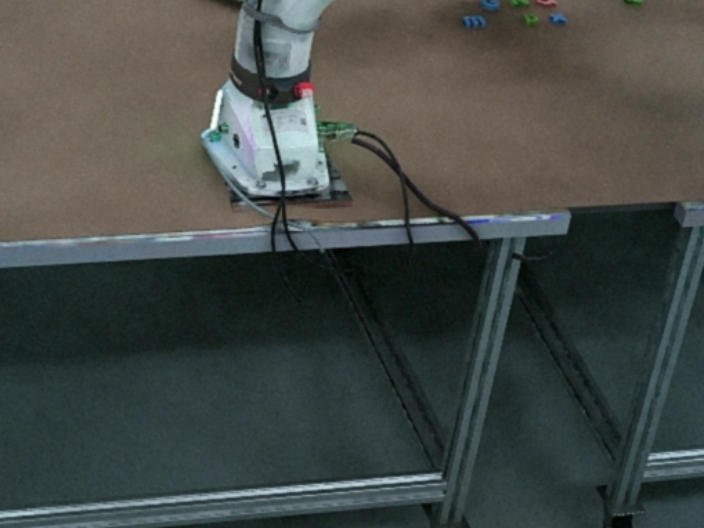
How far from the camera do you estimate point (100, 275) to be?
454.5cm

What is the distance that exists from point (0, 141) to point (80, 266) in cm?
105.8

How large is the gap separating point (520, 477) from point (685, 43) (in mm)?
818

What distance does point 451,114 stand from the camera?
377.0 cm

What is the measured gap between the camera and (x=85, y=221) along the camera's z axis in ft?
11.103

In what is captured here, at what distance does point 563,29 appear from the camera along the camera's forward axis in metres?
4.047

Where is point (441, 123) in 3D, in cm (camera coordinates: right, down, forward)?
(14.1, -22.0, 374.2)

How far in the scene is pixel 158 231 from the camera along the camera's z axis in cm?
339.1

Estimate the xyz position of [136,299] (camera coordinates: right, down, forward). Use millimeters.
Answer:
(-408, 67, 4501)

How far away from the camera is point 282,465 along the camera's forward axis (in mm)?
4171

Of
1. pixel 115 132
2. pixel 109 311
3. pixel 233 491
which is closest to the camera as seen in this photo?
pixel 115 132

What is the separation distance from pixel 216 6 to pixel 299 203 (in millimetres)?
588

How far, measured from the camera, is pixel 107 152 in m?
3.537

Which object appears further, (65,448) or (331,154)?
(65,448)

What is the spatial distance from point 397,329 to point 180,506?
0.890 meters

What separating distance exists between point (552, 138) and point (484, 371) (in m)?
0.385

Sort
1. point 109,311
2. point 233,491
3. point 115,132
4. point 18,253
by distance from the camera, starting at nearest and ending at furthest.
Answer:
point 18,253
point 115,132
point 233,491
point 109,311

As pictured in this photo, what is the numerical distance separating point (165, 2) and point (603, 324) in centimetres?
121.3

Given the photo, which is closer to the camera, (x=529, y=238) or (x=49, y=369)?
(x=49, y=369)

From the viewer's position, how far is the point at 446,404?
4.379 meters

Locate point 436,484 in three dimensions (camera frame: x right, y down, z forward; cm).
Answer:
(13.8, 36.1, 391.0)

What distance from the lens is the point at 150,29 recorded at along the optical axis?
12.622 feet

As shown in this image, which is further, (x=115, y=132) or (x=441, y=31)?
(x=441, y=31)
